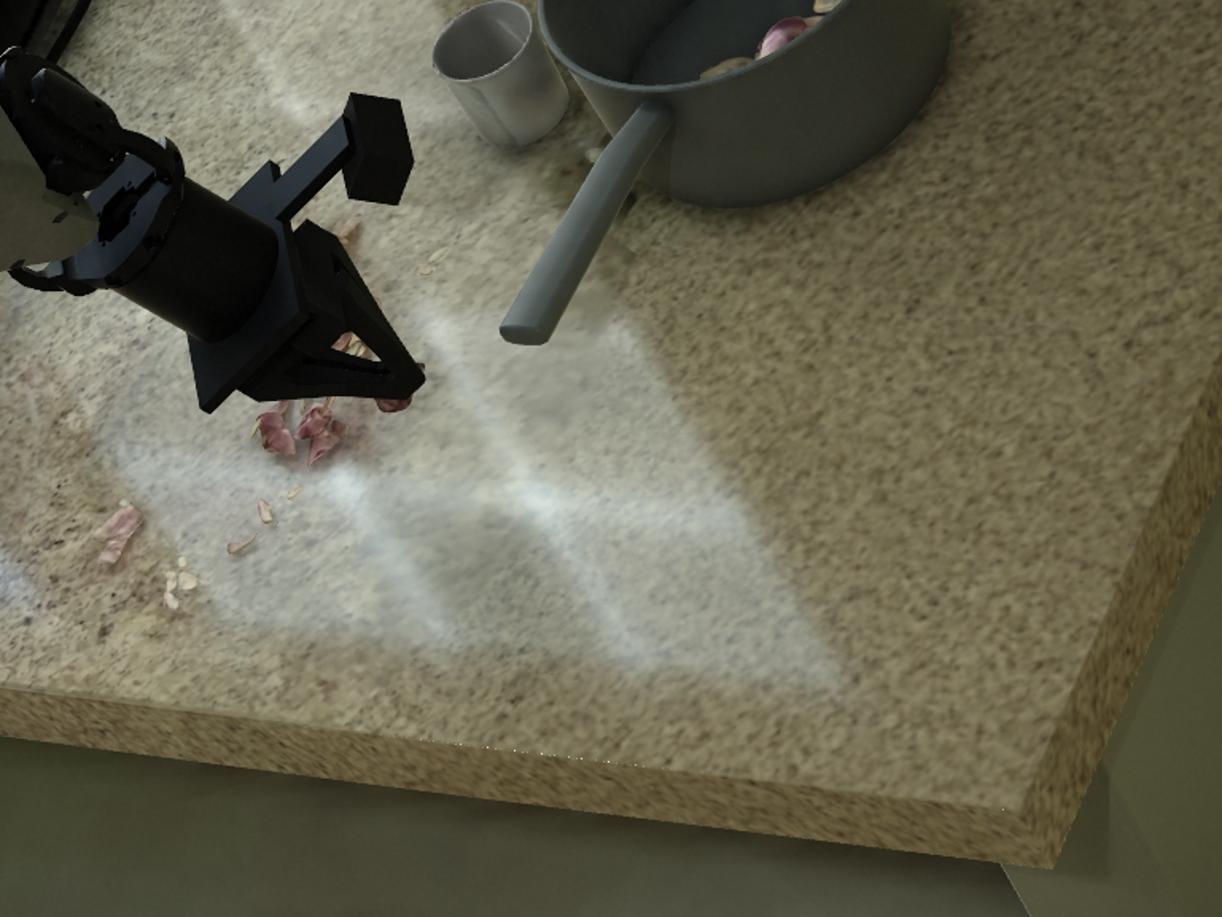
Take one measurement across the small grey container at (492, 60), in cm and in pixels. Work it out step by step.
Real span: about 6.8 cm
Opposite edges: (467, 9), (532, 141)
Apparent span = sqrt((532 - 467)^2 + (141 - 9)^2) = 147 px
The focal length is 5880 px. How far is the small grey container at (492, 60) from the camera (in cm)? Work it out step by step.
Distance from the camera = focal length * real span / apparent span = 5880 * 6.8 / 147 = 272.0 cm
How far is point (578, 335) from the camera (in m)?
2.600
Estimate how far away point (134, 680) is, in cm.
257.5
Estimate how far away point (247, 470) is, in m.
2.633
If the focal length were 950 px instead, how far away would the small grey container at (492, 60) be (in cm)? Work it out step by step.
Distance from the camera = focal length * real span / apparent span = 950 * 6.8 / 147 = 43.9 cm
